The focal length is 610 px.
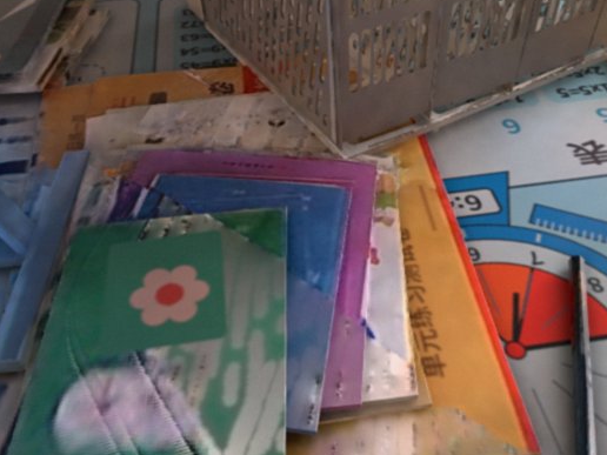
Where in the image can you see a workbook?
(386, 280)

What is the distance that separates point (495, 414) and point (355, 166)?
7.53 inches

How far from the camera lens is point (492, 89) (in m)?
0.479

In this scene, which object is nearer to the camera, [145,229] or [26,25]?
[145,229]

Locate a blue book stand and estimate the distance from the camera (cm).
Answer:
(42, 251), 39.0 cm

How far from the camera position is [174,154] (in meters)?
0.442

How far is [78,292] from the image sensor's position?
348mm

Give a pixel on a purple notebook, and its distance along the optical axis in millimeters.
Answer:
(355, 290), 348 millimeters

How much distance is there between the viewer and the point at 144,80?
532 mm

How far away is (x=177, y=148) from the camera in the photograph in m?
0.453

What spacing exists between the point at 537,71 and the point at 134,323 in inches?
14.45

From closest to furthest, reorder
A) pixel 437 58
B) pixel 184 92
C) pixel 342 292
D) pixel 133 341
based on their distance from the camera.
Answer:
1. pixel 133 341
2. pixel 342 292
3. pixel 437 58
4. pixel 184 92

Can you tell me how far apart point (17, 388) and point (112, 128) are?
0.222m

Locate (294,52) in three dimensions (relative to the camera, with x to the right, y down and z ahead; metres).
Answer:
(-0.006, -0.126, 0.444)

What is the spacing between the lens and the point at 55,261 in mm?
387

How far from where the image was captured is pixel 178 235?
375 mm

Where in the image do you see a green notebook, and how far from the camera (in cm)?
[112, 413], 29.4 cm

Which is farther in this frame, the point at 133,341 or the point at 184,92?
the point at 184,92

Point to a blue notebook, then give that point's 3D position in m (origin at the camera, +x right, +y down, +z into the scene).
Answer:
(312, 303), at (0.005, 0.042, 0.338)

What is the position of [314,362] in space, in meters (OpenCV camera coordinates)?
(0.006, 0.069, 0.312)

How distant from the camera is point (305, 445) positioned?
29.7 cm

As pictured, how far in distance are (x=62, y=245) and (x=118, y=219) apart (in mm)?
40
